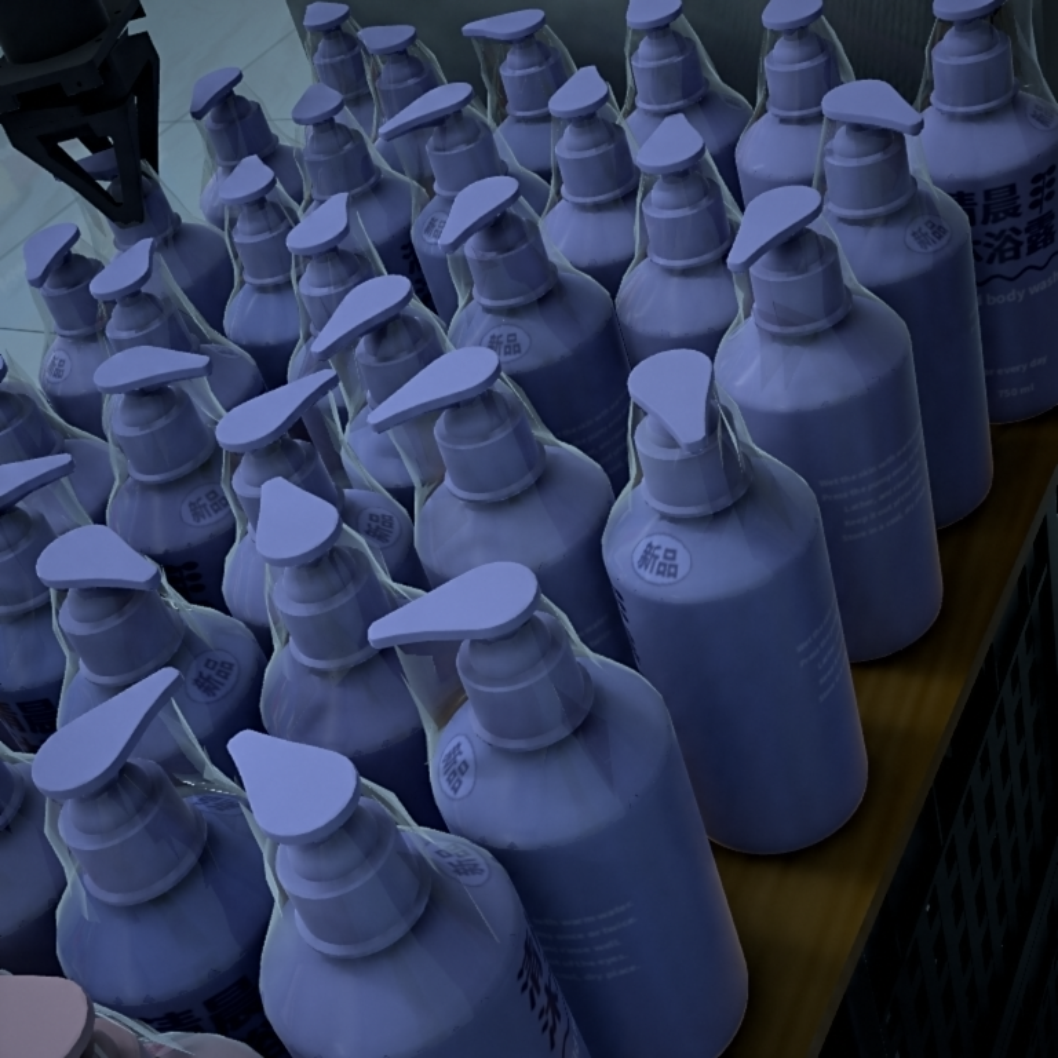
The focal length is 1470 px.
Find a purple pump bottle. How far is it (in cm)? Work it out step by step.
Location: (679, 565)
Edge pixels: (627, 633), (830, 568)
Apparent size = √((830 - 627)² + (633 - 568)²) = 213 px
Physical size ≈ 7.8 cm
Depth = focal length × physical size / apparent size = 1470 × 7.8 / 213 = 53.8 cm
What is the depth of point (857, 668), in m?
0.669
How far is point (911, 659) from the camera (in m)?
0.665
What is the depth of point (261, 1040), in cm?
46.6
